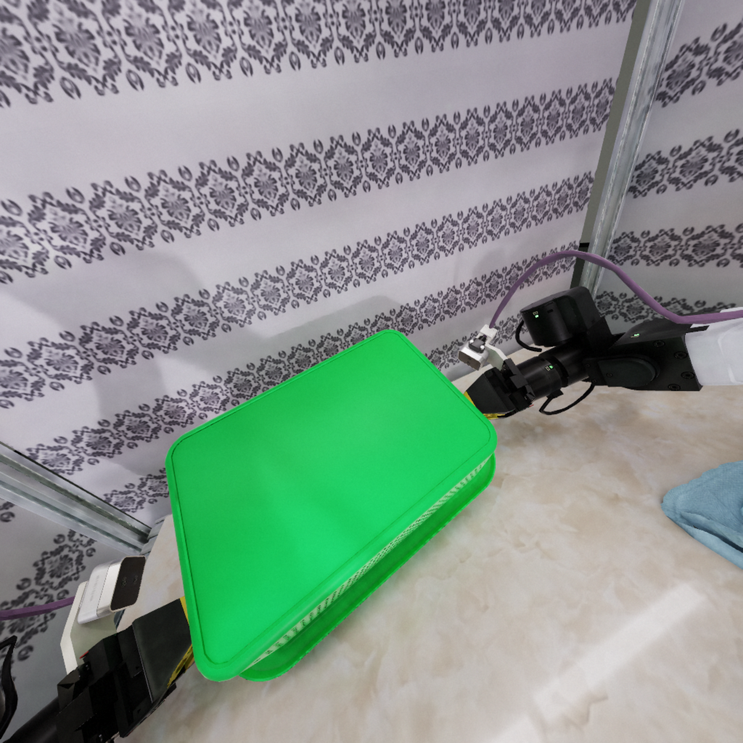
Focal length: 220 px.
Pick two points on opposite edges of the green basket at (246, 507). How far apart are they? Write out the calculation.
Actual size ≈ 26.0 cm
Opposite edges: (222, 414), (380, 585)
Apparent size = √((380 - 222)² + (585 - 414)²) = 233 px
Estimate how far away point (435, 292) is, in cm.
48.0
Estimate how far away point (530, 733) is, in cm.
18.7
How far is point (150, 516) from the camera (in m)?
0.457
